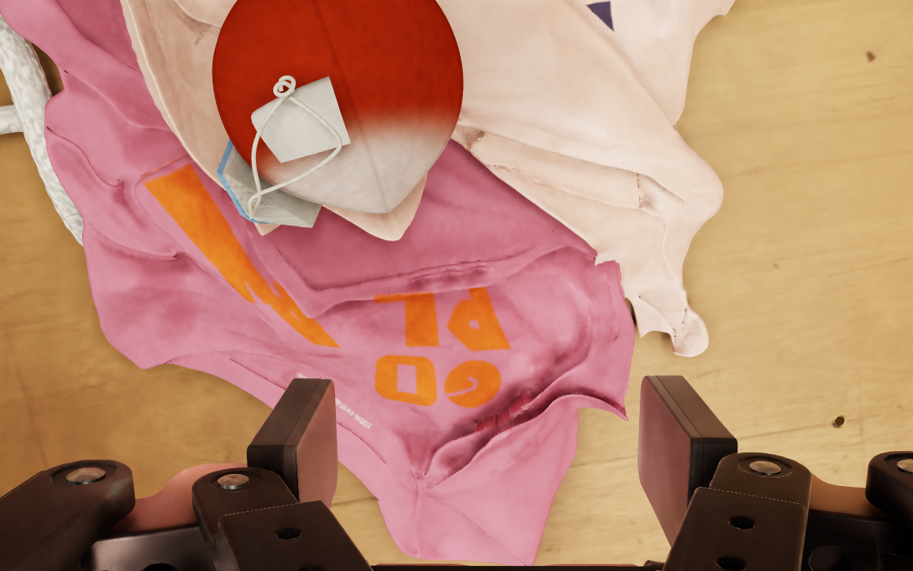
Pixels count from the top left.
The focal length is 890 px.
Q: How far ahead of the fingertips, along the approach axis, is the red radish?
[1] 84 mm [2] 512 mm [3] 154 mm [4] 280 mm
A: 1
Q: Euclidean distance, fingertips → point 454,455?
[1] 45 mm [2] 438 mm [3] 204 mm [4] 95 mm
A: 3
Q: In the image from the wrist camera, what shift lines the gripper up on the red radish?
[1] 39 mm to the left; 63 mm down [2] 39 mm to the right; 63 mm up [3] 39 mm to the right; 63 mm down [4] 39 mm to the left; 63 mm up
A: 4
Q: If the end effector wanted to touch point 471,78, how should it shift along each of its own axes?
[1] 0 mm to the left; 68 mm down; 158 mm forward [2] 0 mm to the left; 68 mm up; 158 mm forward
A: 2
